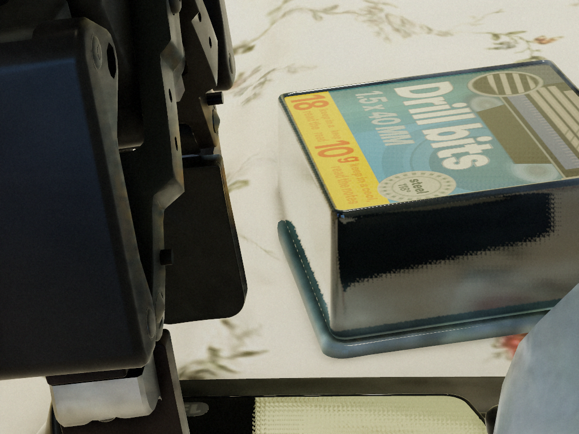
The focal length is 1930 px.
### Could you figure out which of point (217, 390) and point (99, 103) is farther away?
Point (217, 390) lies farther out.

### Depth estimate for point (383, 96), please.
Approximately 53.6 cm.

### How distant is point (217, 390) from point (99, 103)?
It's about 13.7 cm.

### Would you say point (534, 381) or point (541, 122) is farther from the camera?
The more distant is point (541, 122).

